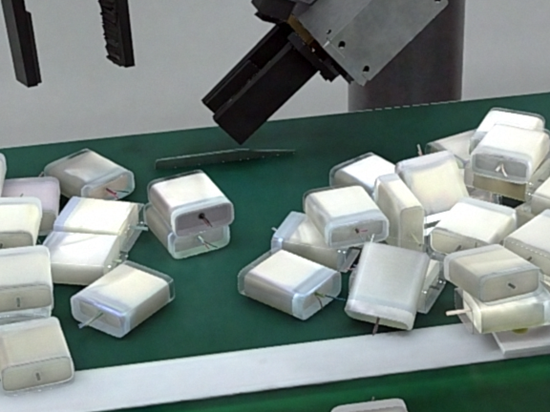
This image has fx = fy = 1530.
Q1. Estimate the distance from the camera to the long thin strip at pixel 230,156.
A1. roughly 1123 millimeters

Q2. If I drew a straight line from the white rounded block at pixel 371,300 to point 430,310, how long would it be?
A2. roughly 46 millimeters

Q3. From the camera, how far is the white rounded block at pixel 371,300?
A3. roughly 925 millimeters

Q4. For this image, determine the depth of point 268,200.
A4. roughly 1073 millimeters

